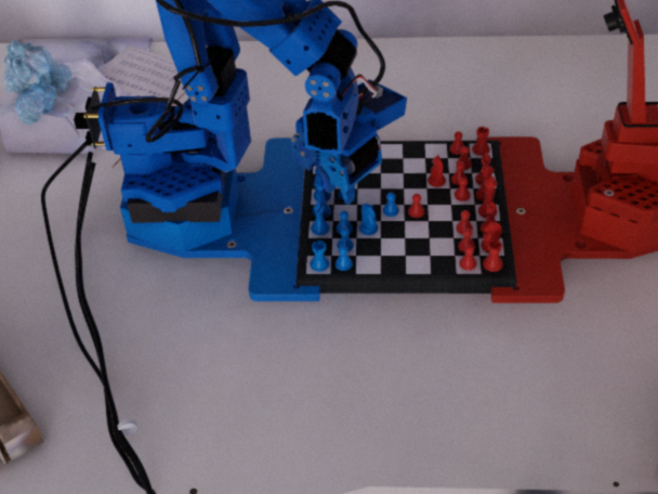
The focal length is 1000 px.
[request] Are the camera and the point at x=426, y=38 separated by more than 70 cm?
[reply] yes
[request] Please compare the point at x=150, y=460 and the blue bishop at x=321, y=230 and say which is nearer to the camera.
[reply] The closer one is the point at x=150, y=460.
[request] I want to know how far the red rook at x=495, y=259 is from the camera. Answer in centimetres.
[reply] Close to 85.5 cm.
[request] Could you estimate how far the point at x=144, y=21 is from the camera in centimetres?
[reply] Its depth is about 113.7 cm.
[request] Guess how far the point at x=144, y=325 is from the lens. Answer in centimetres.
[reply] Depth: 85.6 cm.
